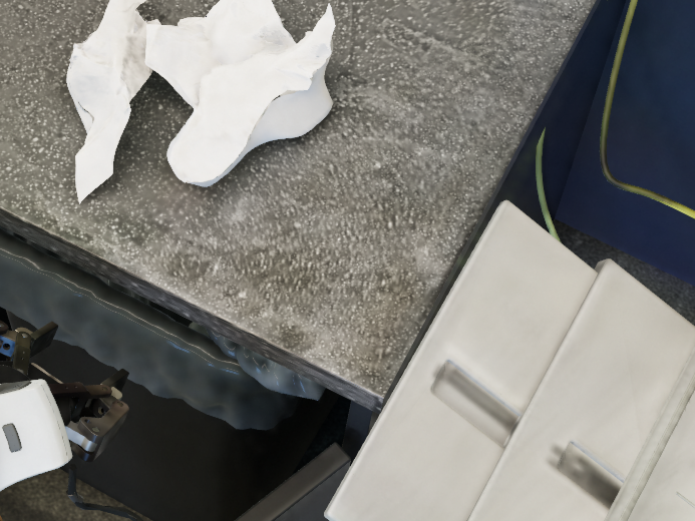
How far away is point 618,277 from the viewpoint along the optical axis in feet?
7.071

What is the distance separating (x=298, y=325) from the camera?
2148 millimetres

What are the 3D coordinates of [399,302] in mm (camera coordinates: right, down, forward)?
(40, 32, 2162)

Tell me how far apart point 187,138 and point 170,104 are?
3.22 inches

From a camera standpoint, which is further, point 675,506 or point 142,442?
point 142,442

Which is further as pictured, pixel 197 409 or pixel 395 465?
pixel 197 409

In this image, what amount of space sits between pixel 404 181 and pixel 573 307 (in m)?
0.173

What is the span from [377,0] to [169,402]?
0.488 meters

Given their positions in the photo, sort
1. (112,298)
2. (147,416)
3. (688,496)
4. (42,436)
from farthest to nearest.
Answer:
(147,416)
(112,298)
(688,496)
(42,436)

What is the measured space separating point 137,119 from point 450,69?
0.254 meters

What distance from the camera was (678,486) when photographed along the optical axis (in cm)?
213.7

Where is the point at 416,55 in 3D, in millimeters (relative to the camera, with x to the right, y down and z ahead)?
(56, -165, 2252)

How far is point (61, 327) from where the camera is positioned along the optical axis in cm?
245.8

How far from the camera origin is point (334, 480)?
7.580 feet

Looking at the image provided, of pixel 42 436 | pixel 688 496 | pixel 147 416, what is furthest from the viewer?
pixel 147 416

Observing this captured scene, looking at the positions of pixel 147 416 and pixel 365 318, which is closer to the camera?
pixel 365 318

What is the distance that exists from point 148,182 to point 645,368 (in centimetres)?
41.0

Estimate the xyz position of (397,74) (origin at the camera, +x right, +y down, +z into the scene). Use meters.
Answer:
(0.040, -0.149, 2.243)

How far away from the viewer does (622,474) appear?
83.74 inches

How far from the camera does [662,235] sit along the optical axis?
3082mm

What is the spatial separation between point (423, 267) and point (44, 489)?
92.8 centimetres

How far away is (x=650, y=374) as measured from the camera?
2154 millimetres

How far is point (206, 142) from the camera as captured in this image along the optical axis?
2144mm
